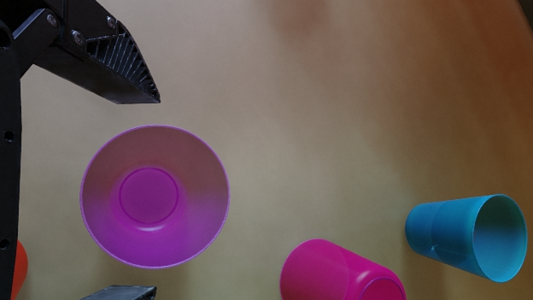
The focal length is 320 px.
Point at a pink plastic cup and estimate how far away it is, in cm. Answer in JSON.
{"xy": [328, 285], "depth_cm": 23.9}
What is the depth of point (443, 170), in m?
0.38
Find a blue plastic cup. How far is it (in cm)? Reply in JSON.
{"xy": [490, 239], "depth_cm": 32.3}
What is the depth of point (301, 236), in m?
0.30
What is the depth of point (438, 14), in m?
0.39
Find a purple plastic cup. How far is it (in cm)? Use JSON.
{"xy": [145, 189], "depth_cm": 24.8}
